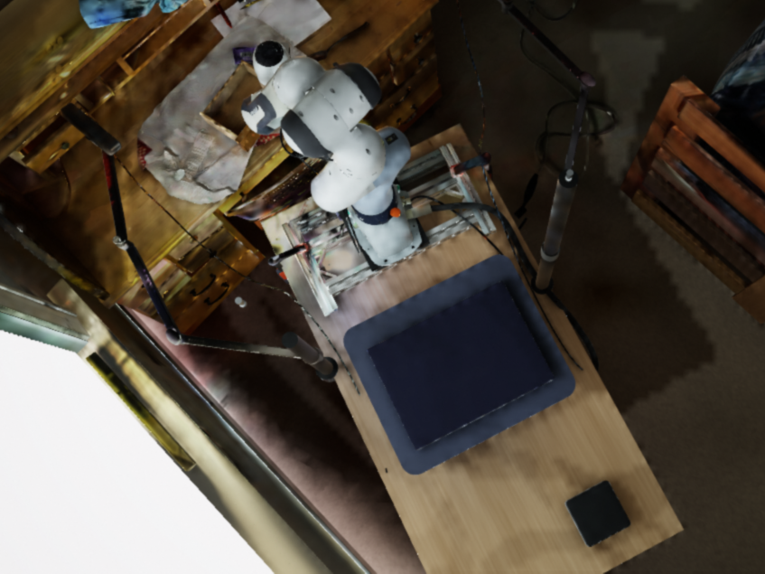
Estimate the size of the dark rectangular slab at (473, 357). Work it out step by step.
Actual size ≈ 35.8 cm
Endpoints: (391, 400), (528, 329)
Size in the image = √((528 − 391)² + (400 − 329)²) = 154 px
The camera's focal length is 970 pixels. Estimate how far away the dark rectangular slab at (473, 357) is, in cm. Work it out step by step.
Depth = focal length × actual size ÷ size in the image = 970 × 35.8 ÷ 154 = 225.5 cm
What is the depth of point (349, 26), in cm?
277.1
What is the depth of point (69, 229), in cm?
265.4
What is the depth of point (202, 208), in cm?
265.3
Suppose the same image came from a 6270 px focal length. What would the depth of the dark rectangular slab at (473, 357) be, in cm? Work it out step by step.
Depth = focal length × actual size ÷ size in the image = 6270 × 35.8 ÷ 154 = 1457.6 cm
